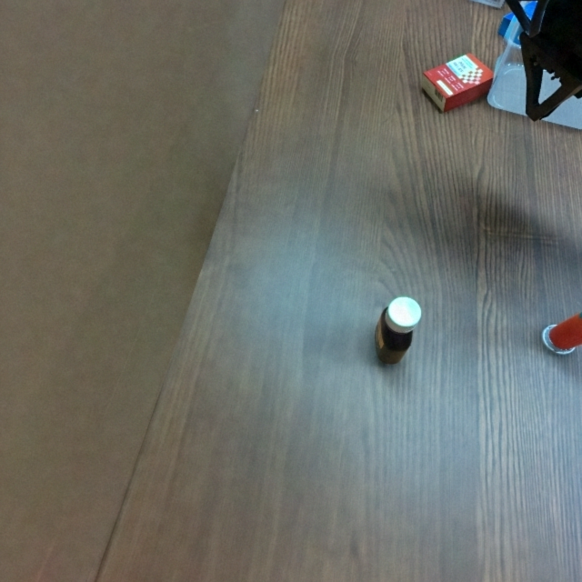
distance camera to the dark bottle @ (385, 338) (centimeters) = 36
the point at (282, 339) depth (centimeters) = 45
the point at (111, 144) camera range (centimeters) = 30
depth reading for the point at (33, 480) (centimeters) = 27
